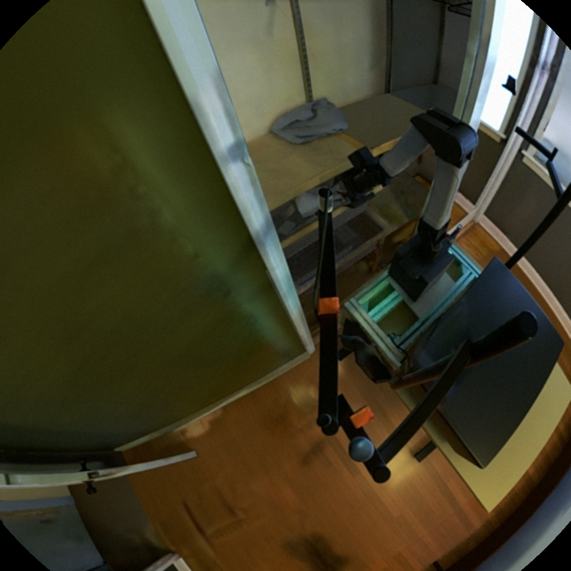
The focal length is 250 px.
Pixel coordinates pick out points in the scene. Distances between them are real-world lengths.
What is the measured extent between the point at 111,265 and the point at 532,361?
1082mm

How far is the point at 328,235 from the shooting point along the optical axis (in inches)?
12.67

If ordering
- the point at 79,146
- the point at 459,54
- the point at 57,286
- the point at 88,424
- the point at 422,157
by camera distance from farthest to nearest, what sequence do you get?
1. the point at 422,157
2. the point at 459,54
3. the point at 88,424
4. the point at 57,286
5. the point at 79,146

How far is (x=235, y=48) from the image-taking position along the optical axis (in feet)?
2.263

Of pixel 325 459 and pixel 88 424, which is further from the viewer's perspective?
pixel 325 459

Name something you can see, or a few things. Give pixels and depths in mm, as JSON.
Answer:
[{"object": "open door", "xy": [87, 476], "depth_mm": 580}, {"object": "grey cloth", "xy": [306, 127], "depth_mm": 1017}]

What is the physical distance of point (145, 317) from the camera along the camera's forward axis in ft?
1.673

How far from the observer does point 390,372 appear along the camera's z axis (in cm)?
73.4

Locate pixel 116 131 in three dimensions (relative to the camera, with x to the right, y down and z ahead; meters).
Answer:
(-0.199, -0.182, 0.216)

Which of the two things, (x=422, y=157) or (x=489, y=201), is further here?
(x=422, y=157)

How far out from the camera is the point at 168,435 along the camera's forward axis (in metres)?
1.506

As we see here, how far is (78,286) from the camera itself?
1.127 ft

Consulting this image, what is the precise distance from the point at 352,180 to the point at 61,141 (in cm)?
76.2

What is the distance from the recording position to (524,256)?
1.492 metres

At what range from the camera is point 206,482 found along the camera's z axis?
52.21 inches

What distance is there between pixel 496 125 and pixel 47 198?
5.096 feet

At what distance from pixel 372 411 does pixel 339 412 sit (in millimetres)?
1403

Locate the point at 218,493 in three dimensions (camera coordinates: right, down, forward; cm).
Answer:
(-45.6, 140.8, 128.4)
